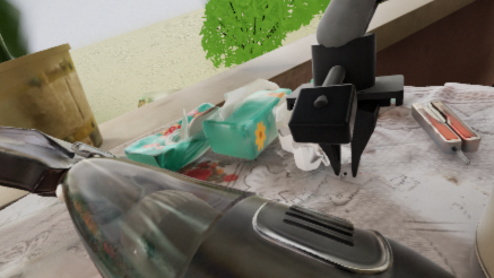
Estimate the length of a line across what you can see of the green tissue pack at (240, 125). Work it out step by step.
Actual size ≈ 12.1 cm
Endpoints: (231, 155), (255, 81)
Size in the image = √((255 - 231)² + (155 - 81)²) = 78 px
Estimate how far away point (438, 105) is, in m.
0.340
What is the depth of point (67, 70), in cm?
56.5
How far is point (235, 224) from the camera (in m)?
0.133
